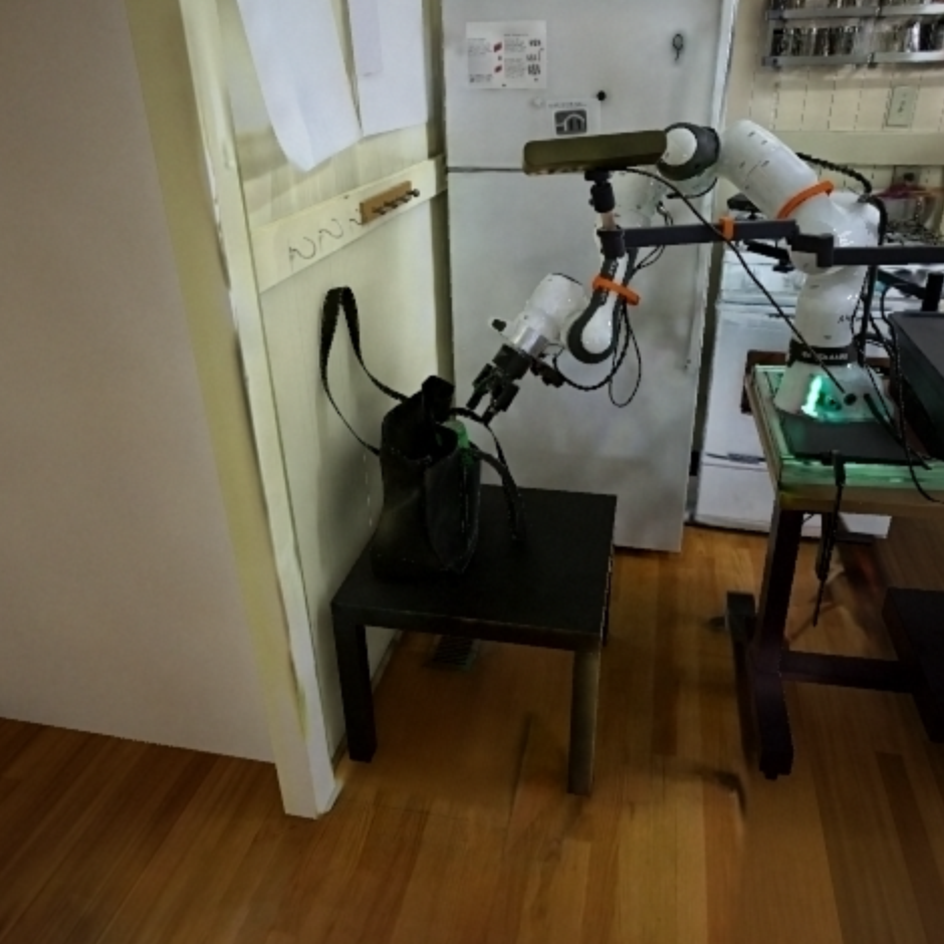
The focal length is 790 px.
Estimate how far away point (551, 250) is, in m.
2.15
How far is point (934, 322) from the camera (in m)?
1.68
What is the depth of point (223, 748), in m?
1.83
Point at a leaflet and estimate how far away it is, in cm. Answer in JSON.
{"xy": [519, 55], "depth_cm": 195.2}
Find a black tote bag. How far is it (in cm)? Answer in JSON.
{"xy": [422, 489], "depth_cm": 153.5}
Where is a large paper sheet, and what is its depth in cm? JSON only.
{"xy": [312, 65], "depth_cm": 129.5}
